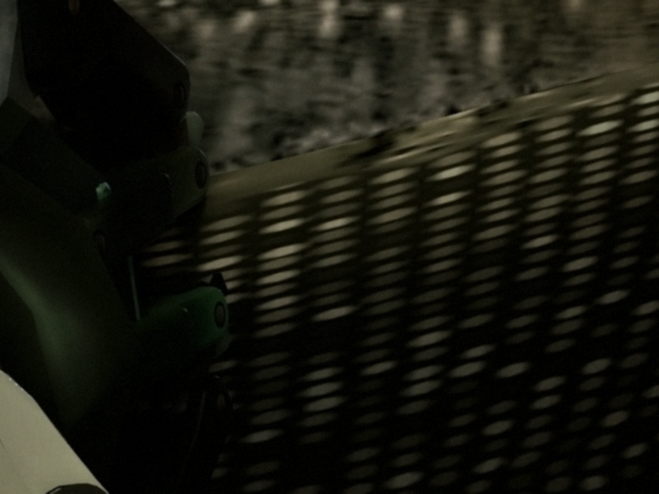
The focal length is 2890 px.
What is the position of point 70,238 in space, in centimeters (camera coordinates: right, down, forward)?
(-4.6, -0.1, 51.3)

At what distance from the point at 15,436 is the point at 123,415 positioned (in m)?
0.071

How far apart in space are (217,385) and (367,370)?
51 mm

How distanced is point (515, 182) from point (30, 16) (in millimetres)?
128

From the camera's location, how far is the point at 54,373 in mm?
494

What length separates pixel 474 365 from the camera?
2.145ft

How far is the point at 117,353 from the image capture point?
0.511 meters

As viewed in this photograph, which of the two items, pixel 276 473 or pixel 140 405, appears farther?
pixel 276 473

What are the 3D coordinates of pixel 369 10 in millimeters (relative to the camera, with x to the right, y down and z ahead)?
(9, -52, 636)

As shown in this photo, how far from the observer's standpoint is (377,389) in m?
0.649

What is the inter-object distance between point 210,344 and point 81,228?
0.303ft

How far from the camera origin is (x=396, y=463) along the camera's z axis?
2.200 feet

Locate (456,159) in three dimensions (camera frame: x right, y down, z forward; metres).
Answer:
(0.027, -0.019, 0.620)

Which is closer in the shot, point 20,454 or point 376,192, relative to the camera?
point 20,454

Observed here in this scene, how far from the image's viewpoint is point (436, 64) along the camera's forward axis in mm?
628

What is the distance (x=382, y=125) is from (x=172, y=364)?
0.077 metres

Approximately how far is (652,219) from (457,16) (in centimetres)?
6.3

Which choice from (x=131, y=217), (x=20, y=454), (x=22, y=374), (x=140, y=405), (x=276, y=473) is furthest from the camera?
(x=276, y=473)

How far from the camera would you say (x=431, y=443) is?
66.9 centimetres

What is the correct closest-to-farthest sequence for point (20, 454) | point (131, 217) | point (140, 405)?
point (20, 454) < point (131, 217) < point (140, 405)

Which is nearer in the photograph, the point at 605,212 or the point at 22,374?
the point at 22,374

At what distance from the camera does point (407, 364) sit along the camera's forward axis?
25.46 inches

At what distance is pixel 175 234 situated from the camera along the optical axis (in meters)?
0.608
